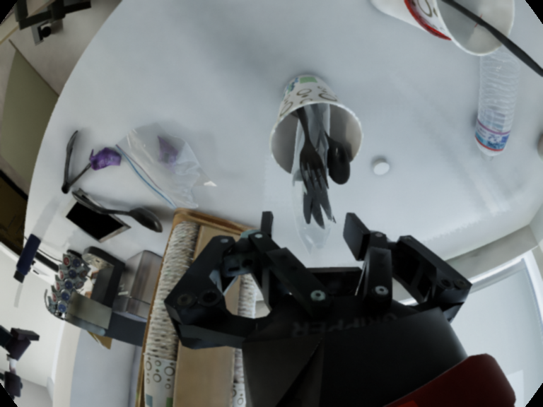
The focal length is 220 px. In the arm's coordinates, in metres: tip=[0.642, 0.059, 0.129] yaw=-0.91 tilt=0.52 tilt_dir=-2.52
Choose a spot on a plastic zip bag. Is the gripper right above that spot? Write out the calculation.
Plastic zip bag: at (166, 151)
Going straight down, the gripper lands at: (305, 185)
Error right in the image: about -0.190 m
Error up in the image: about -0.046 m (measured parallel to the ground, though from here the point appears above the landing spot)
Image right, in the arm's axes = (cos(yaw), sin(yaw)) = (cos(-0.91), sin(-0.91)) = (0.614, -0.790)
Image up, in the arm's axes = (-sin(yaw), cos(yaw)) = (0.790, 0.614)
Move = error right * image right + error up * image up = -0.190 * (0.614, -0.790) + (-0.046) * (0.790, 0.614) = (-0.153, 0.122) m
New position = tip + move = (0.642, 0.059) + (-0.153, 0.122) = (0.489, 0.181) m
Distance to move = sqrt((-0.153)^2 + 0.122^2) = 0.196 m
Lined up (within 0.02 m)? 0.196 >= 0.02, so no
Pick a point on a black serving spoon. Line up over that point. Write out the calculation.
Black serving spoon: at (155, 224)
Going straight down, the gripper lands at: (305, 185)
Error right in the image: about -0.307 m
Error up in the image: about -0.271 m
Image right, in the arm's axes = (cos(yaw), sin(yaw)) = (cos(-0.91), sin(-0.91)) = (0.614, -0.790)
Image up, in the arm's axes = (-sin(yaw), cos(yaw)) = (0.790, 0.614)
Move = error right * image right + error up * image up = -0.307 * (0.614, -0.790) + (-0.271) * (0.790, 0.614) = (-0.403, 0.076) m
New position = tip + move = (0.642, 0.059) + (-0.403, 0.076) = (0.239, 0.135) m
Distance to move = sqrt((-0.403)^2 + 0.076^2) = 0.410 m
Already lined up (within 0.02 m)? 0.410 >= 0.02, so no
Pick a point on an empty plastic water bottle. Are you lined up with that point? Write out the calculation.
Empty plastic water bottle: at (500, 92)
Going straight down, the gripper lands at: (305, 185)
Error right in the image: about 0.270 m
Error up in the image: about 0.122 m
Image right, in the arm's axes = (cos(yaw), sin(yaw)) = (cos(-0.91), sin(-0.91)) = (0.614, -0.790)
Image up, in the arm's axes = (-sin(yaw), cos(yaw)) = (0.790, 0.614)
Move = error right * image right + error up * image up = 0.270 * (0.614, -0.790) + 0.122 * (0.790, 0.614) = (0.262, -0.138) m
New position = tip + move = (0.642, 0.059) + (0.262, -0.138) = (0.904, -0.079) m
Distance to move = sqrt(0.262^2 + (-0.138)^2) = 0.296 m
Lined up (within 0.02 m)? 0.296 >= 0.02, so no
